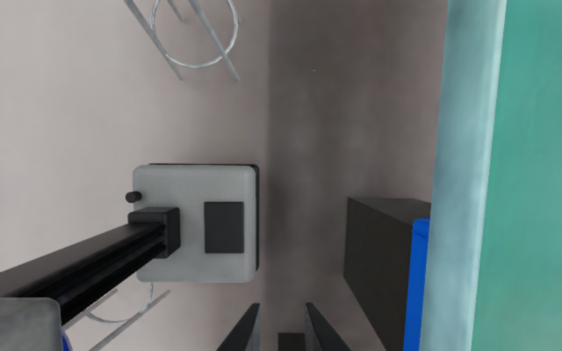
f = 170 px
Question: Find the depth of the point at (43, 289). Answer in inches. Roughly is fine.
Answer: ~11in

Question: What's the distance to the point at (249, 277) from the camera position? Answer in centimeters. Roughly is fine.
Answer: ~67cm

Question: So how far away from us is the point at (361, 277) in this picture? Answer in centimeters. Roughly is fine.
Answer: ~69cm

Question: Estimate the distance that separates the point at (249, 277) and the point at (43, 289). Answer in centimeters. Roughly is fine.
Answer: ~53cm

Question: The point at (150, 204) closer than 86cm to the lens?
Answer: yes

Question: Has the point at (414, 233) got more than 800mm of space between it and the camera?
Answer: no

